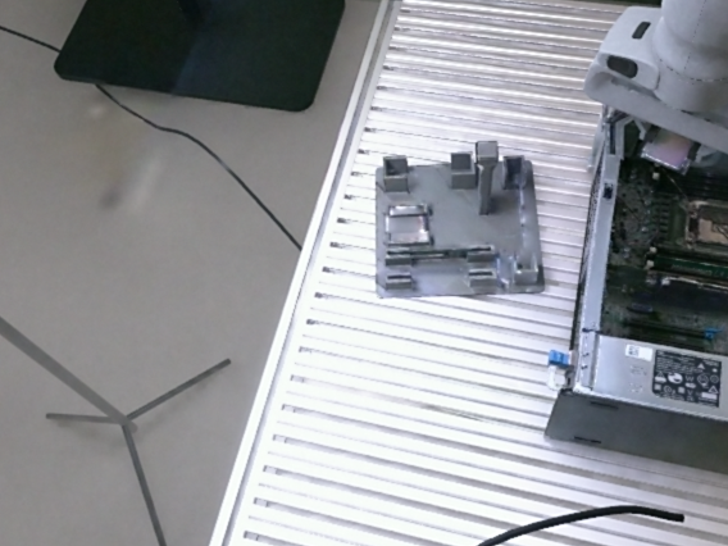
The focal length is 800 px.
Depth-wise, the grey parts holder tray @ (446, 213) or pixel (660, 431): which comes first?
Answer:
Pixel (660, 431)
Distance between the memory module @ (679, 265) and pixel (708, 151) please
Answer:
0.23 m
Given pixel (63, 182) and the memory module @ (679, 265), return the one closer to the camera.
Answer:
The memory module @ (679, 265)
